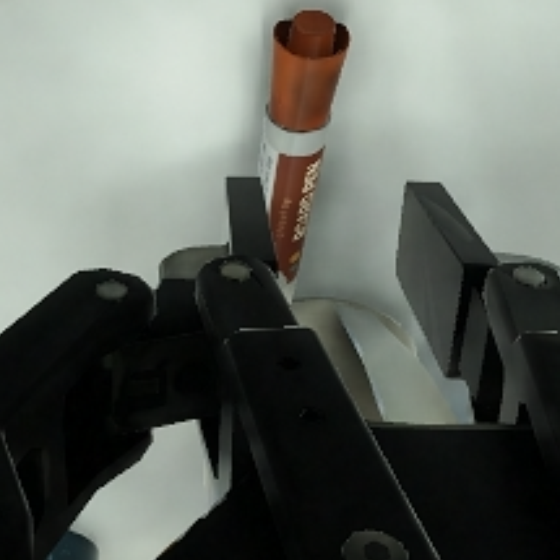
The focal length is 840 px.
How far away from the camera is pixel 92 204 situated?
0.852ft

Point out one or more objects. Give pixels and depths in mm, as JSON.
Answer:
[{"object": "marker", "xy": [316, 35], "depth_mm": 197}]

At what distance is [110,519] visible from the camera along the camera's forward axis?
0.48 m

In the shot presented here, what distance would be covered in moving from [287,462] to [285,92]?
0.453 feet

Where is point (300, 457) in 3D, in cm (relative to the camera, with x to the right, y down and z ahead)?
(0.2, 1.7, 8.7)

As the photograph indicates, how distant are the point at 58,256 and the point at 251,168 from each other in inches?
3.03

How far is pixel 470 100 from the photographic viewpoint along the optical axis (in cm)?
23.5

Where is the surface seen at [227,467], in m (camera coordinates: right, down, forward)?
(-0.007, 0.023, 0.112)

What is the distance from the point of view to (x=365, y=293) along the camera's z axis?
1.020 feet

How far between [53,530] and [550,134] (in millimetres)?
188

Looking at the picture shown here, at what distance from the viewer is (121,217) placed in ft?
0.87

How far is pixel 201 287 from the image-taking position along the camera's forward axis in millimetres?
124

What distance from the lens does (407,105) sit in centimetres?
23.5

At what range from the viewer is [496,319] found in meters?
0.13
